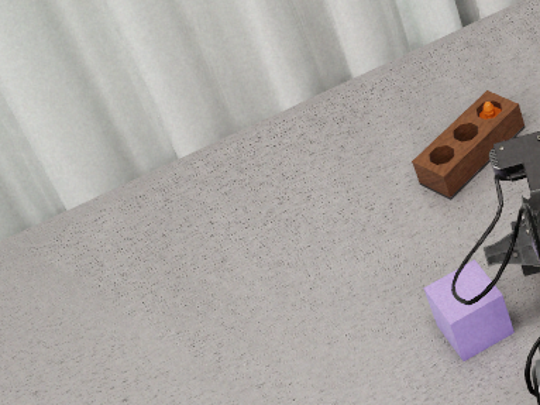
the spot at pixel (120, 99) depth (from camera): 1.93 m
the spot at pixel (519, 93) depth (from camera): 1.86 m
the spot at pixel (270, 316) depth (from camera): 1.74 m
